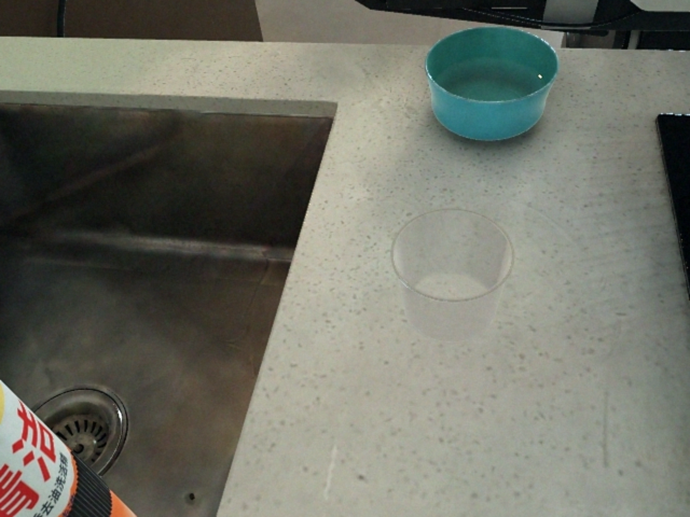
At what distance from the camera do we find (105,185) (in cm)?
76.9

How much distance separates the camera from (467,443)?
395mm

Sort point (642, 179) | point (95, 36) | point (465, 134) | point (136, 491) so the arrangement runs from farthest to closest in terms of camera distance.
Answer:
point (95, 36) → point (136, 491) → point (465, 134) → point (642, 179)

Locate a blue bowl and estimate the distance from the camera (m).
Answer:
(490, 70), 0.594 m

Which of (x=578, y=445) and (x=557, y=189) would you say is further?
(x=557, y=189)

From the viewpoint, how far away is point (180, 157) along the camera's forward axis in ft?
2.341

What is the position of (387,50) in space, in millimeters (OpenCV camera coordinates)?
(44, -214, 672)

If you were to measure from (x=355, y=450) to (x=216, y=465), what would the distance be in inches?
10.82

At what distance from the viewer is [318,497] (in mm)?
383

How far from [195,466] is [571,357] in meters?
0.380

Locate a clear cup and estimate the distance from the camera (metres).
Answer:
[444,268], 0.476 metres

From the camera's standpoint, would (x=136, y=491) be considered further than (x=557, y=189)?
Yes

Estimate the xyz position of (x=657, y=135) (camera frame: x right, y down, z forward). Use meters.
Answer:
(0.264, -0.104, 0.552)

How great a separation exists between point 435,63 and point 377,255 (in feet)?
0.667

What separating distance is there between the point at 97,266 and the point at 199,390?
23.7cm

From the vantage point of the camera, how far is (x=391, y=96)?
621 millimetres

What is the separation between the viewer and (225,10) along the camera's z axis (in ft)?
6.156

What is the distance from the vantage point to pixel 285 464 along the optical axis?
39.7cm

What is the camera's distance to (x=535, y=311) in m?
0.451
